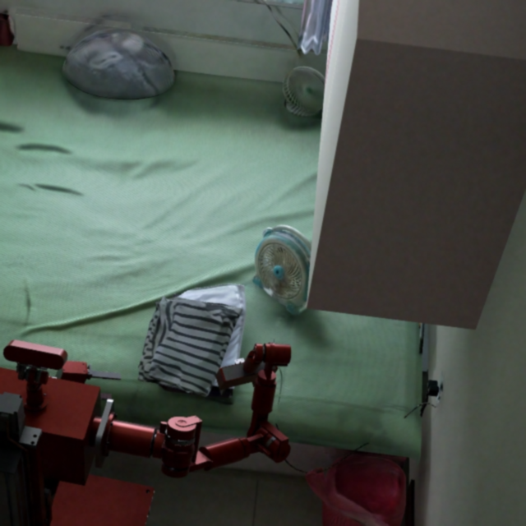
Any idea how wide the grey stuffed bag seen at (115,67) is, in meters? Tell me briefly.
Maybe 0.26 meters.
Estimate the distance that separates the grey stuffed bag seen at (115,67) and the small round fan seen at (311,89). Give it in meters. Tell me briefly.
Somewhere around 0.74 meters.
From the image, estimate how long the grey stuffed bag seen at (115,67) really is. Give it in meters. Tell me briefly.
About 0.41 meters, I think.
